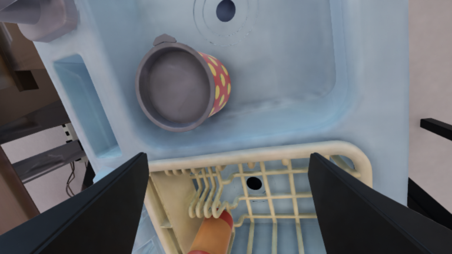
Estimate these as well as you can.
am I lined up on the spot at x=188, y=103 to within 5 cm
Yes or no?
yes
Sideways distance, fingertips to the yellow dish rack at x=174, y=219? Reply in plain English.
Roughly 5.1 cm left.
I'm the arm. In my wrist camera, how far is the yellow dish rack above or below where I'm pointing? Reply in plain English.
9.9 cm down in the wrist view.
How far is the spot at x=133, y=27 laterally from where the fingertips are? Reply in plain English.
Approximately 8.8 cm left.
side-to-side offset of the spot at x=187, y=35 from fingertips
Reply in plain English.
For the spot at x=187, y=35: 3.8 cm left.
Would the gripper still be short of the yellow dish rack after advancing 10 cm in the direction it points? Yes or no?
no
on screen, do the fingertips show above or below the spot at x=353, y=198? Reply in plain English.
The fingertips appear above the spot at x=353, y=198 in the photo.
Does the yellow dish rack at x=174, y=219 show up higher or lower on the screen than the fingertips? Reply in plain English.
In the photo, the yellow dish rack at x=174, y=219 appears lower than the fingertips.
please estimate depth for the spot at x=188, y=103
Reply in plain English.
It's 15.1 cm away.
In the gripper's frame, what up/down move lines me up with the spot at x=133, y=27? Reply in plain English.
You'd move 7.9 cm up.
